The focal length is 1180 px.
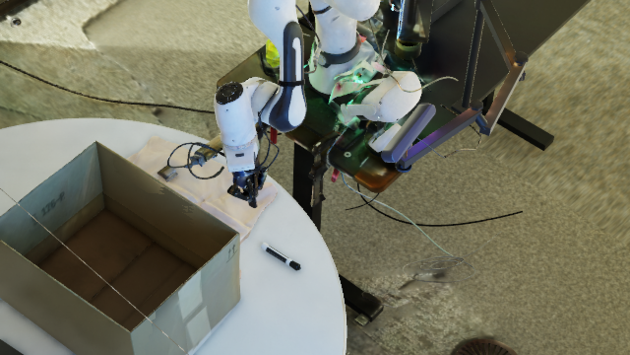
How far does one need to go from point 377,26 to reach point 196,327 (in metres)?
1.188

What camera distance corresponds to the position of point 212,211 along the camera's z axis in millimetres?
3073

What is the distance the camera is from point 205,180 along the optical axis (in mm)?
3158

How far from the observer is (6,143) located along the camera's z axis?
3.235 m

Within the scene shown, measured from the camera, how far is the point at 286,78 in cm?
273.3

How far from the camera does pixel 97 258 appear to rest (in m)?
2.972

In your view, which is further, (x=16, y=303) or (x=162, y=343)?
(x=16, y=303)

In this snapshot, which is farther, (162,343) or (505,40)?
(505,40)

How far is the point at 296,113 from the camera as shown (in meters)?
2.764

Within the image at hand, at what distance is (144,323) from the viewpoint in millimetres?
2559

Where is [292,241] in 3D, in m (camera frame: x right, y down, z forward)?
(-0.057, 0.163, 3.041)

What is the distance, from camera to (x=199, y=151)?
113.11 inches

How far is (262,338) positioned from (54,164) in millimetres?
793

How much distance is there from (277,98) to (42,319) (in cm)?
76.3

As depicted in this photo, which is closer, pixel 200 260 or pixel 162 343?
pixel 162 343

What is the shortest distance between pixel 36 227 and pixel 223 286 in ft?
1.575

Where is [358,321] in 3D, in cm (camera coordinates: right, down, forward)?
(13.6, 44.9, 368.1)
